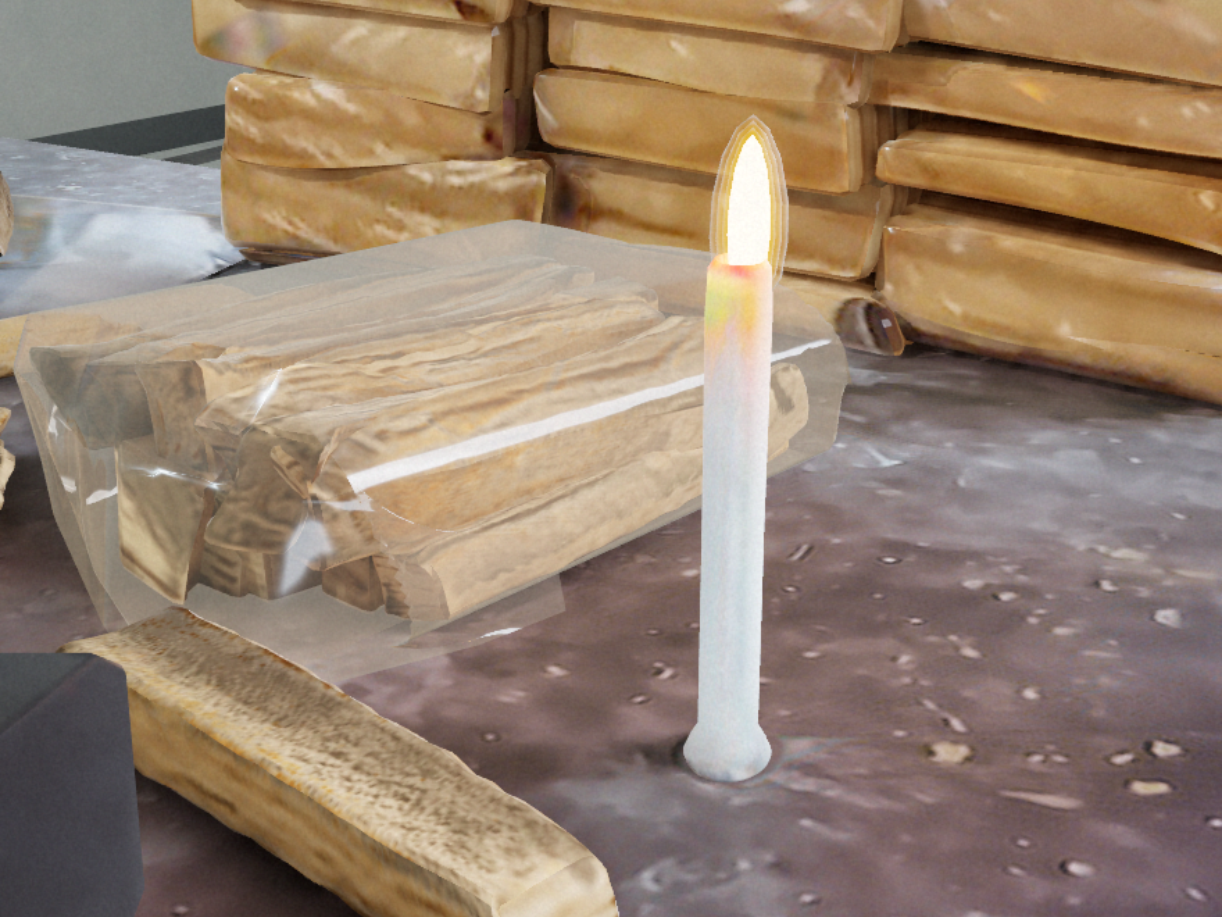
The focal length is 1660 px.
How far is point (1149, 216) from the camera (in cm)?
73.2
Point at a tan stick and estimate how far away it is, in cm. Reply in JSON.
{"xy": [349, 802], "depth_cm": 38.9}
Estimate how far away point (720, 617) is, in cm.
43.3
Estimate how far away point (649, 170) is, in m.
0.859
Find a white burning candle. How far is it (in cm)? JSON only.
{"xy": [743, 413], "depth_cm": 41.4}
